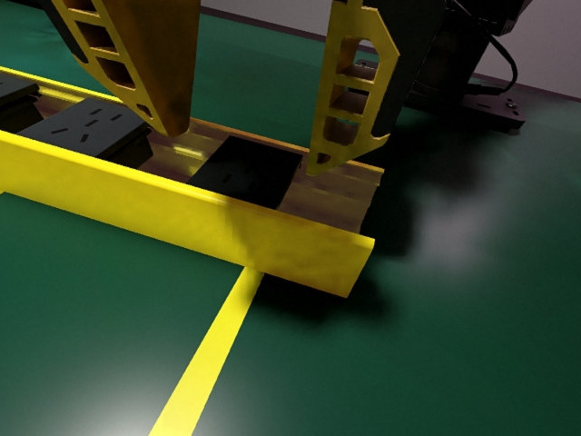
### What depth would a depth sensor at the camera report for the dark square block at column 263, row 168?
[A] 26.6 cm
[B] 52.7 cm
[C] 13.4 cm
C

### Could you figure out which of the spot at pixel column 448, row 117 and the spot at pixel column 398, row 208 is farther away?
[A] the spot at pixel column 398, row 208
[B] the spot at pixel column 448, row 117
B

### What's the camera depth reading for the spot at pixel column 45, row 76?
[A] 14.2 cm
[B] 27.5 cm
B

